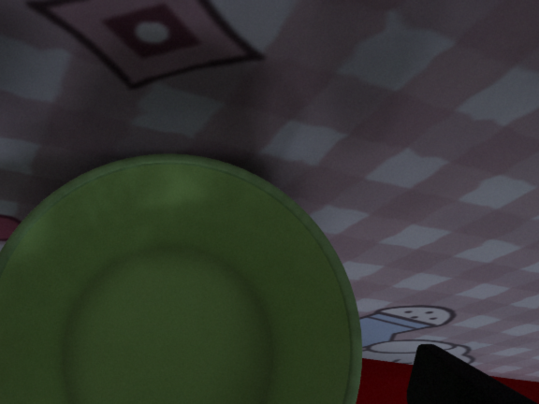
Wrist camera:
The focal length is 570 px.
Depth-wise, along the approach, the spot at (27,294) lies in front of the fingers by 0.5cm.
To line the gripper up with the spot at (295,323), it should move 2.2cm right and 0.2cm up.
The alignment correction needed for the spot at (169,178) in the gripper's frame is 0.4cm left and 3.3cm up.
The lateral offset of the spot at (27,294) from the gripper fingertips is 3.2cm left.
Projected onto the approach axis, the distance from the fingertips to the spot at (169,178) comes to 1.6cm.
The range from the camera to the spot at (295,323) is 12.2cm.
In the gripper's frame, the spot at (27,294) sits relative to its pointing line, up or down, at 1.3cm up.
